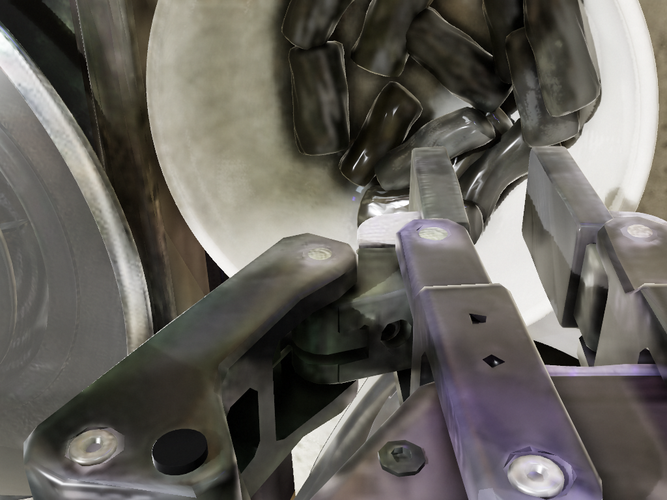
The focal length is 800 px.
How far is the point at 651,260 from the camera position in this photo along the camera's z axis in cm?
12.0

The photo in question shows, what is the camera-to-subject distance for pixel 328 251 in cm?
12.3

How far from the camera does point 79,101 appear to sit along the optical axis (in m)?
0.31

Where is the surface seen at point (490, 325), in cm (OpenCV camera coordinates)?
(1.9, 0.9, 9.8)

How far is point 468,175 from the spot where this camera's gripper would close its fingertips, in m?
0.13

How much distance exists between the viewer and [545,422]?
3.26 inches

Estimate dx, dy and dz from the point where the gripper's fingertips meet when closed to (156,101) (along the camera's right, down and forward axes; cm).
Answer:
(-9.0, -3.5, 8.9)

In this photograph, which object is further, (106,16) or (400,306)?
(106,16)

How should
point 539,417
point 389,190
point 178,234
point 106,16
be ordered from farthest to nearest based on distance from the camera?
point 178,234 > point 389,190 > point 106,16 > point 539,417

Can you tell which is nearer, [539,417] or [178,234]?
[539,417]

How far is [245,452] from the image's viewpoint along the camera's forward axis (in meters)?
0.11

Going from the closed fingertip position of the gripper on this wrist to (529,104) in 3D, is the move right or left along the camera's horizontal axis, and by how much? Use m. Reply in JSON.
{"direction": "right", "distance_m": 0.033}

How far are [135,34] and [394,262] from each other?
7.42 inches

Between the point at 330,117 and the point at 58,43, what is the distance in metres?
0.11

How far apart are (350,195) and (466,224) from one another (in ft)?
0.62

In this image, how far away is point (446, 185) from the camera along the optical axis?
0.15 m

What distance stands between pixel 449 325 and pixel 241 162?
21.0 cm

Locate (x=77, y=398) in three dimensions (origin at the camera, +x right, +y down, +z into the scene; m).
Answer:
(-0.030, 0.017, 0.093)

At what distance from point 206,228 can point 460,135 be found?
0.10 meters

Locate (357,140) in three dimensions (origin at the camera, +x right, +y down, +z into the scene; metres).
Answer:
(0.009, -0.043, 0.312)

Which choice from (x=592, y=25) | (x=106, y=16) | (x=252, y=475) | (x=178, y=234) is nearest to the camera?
(x=252, y=475)

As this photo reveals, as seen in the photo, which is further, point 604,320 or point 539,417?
point 604,320

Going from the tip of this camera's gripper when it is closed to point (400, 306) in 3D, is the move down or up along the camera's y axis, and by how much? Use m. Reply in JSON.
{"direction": "down", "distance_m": 0.022}

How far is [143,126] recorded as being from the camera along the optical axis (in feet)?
0.97

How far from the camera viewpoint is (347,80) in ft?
1.04

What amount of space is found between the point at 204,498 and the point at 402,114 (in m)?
0.24

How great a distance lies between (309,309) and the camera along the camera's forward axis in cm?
11.6
